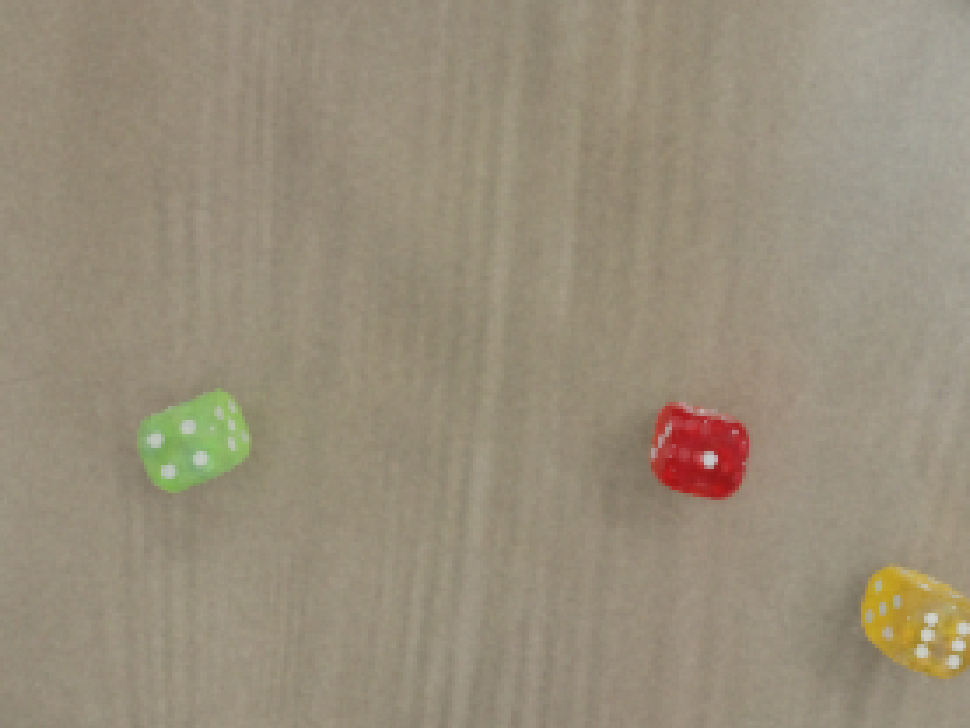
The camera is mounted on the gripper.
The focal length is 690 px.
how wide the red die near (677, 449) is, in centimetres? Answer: ~1.7 cm.
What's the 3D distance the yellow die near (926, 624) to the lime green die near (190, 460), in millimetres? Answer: ~132 mm.
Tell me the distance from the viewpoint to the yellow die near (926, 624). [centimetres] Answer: ~12.1 cm.
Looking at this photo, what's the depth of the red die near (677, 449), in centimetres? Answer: ~12.0 cm.
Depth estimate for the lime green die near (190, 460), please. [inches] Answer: ~4.7 in.
